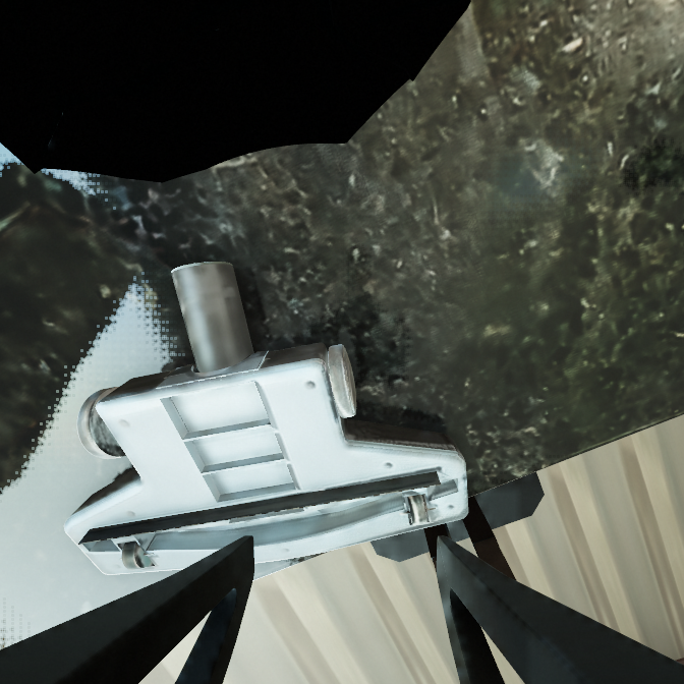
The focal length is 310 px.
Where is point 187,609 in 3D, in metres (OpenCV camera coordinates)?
(-0.031, 0.056, 0.064)

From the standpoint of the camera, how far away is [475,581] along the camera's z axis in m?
0.07

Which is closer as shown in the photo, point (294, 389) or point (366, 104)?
point (366, 104)

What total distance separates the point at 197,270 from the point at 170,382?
5.4 cm

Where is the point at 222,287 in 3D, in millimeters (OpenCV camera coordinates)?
(-56, -25, 155)

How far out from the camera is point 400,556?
1.05m

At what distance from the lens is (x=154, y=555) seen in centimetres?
19.0

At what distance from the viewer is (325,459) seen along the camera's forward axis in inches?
6.26

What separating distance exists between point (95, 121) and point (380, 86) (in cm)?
1.2

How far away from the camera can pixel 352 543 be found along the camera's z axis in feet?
0.60

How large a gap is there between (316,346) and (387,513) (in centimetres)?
10.6

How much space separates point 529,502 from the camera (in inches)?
38.74

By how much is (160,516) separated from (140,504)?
0.01m

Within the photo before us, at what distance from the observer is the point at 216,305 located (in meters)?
0.15

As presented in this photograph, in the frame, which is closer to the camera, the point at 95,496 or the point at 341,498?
the point at 341,498

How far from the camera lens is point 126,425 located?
0.15m

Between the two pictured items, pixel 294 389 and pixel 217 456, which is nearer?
pixel 294 389

